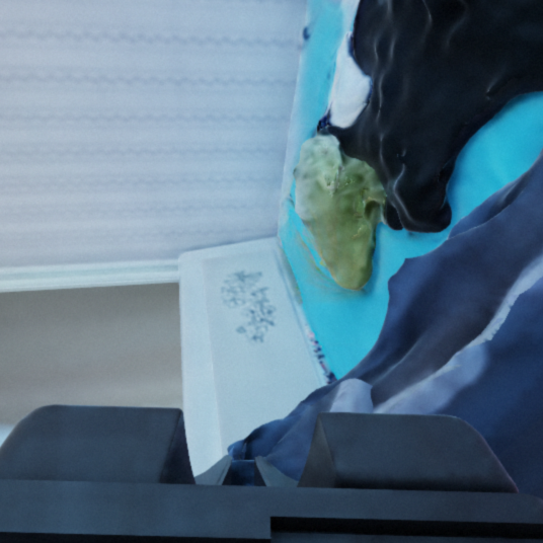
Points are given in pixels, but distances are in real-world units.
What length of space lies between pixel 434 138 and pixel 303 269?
0.830 meters

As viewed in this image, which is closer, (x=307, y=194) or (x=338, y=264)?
(x=338, y=264)

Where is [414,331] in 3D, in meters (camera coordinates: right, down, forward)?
(0.059, 0.025, 0.163)

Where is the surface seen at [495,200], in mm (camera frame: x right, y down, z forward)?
(92, -29, 167)

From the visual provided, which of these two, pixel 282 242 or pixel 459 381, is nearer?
pixel 459 381

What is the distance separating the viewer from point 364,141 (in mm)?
848

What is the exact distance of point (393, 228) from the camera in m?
0.797

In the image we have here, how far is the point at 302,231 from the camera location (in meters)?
1.402

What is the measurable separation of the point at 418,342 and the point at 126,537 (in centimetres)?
14.1

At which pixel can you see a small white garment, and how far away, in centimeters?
(342, 96), 92.1 centimeters

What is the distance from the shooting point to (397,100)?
28.34 inches

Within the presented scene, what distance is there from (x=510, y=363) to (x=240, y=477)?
10.4cm

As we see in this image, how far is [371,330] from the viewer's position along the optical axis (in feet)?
3.031

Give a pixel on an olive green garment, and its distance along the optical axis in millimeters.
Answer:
(354, 208), 820 millimeters

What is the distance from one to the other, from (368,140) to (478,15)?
31.1 centimetres

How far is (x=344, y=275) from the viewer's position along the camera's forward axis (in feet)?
3.001

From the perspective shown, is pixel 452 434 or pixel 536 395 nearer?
pixel 452 434

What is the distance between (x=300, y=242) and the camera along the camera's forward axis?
4.707 ft

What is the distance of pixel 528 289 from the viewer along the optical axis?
0.128 meters
